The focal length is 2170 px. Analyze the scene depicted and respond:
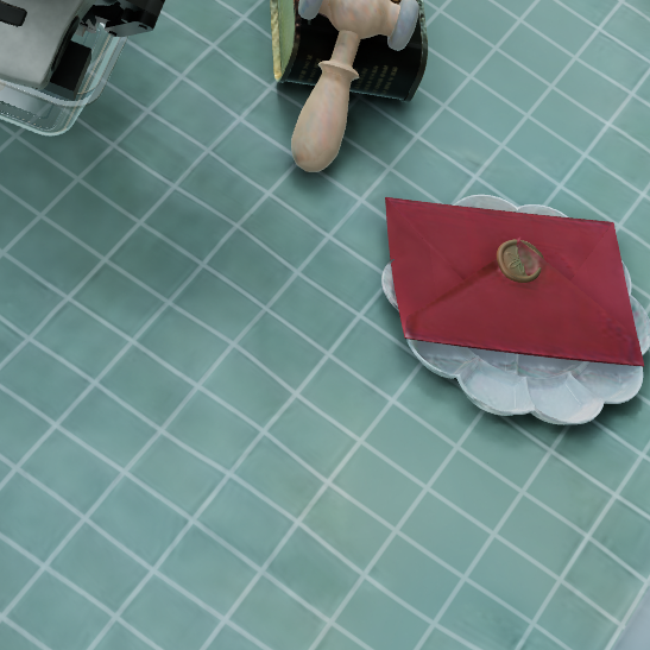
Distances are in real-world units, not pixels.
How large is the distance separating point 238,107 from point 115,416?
10.44 inches

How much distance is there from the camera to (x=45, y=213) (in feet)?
4.38

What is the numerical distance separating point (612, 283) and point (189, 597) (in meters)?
0.38

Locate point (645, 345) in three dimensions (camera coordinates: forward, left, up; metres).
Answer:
(1.401, -0.207, -0.013)

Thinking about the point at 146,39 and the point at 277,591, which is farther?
the point at 146,39

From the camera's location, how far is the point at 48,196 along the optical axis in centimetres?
134.4

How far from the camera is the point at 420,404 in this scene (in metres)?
1.33

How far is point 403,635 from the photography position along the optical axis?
123.6 cm

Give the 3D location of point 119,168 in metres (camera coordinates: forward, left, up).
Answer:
(1.373, 0.130, 0.099)

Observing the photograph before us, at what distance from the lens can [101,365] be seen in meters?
1.28

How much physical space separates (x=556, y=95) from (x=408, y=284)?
0.778 feet

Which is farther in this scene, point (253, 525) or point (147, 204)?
point (147, 204)

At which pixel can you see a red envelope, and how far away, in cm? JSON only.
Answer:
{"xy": [467, 278], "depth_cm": 137.6}

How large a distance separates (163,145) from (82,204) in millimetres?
77

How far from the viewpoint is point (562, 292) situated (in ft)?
4.54

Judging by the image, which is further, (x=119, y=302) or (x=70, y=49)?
(x=119, y=302)

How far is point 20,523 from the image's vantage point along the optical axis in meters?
1.21

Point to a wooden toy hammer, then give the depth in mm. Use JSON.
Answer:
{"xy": [363, 18], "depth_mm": 1399}

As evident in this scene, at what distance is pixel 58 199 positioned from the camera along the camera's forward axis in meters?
1.34
